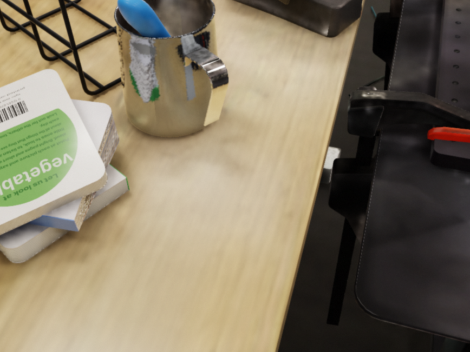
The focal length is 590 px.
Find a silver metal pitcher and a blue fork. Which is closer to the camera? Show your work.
Silver metal pitcher: at (183, 84), depth ≈ 40.4 cm
Blue fork: at (143, 20), depth ≈ 36.4 cm
Compare the depths: 36.4 < 40.4
Closer to the camera: blue fork
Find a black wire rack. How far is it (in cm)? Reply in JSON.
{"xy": [102, 87], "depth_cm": 47.5}
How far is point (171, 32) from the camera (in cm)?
45.6
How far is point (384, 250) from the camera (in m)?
0.41
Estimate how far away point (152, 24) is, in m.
0.37
